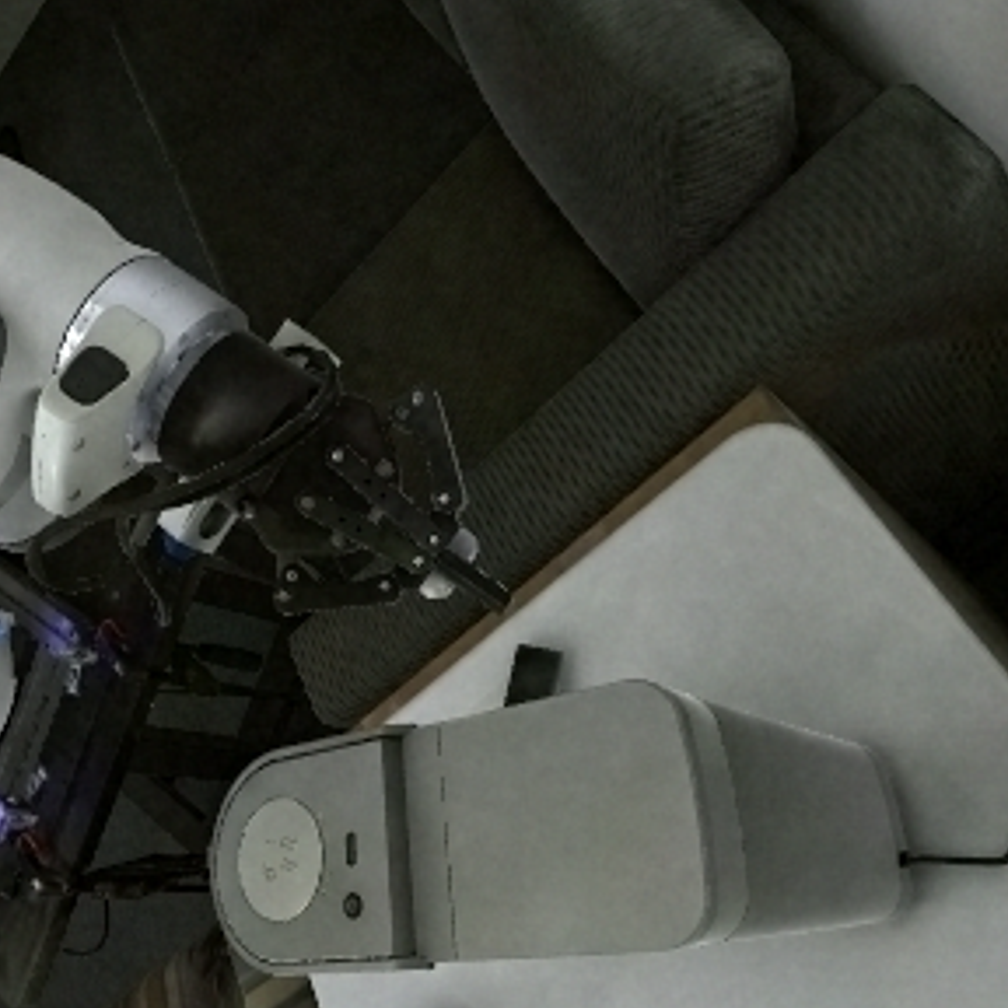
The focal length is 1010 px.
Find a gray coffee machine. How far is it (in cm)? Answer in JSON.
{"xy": [495, 831], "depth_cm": 44.8}
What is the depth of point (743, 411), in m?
0.780
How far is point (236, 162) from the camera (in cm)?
167.2
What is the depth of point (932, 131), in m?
0.743
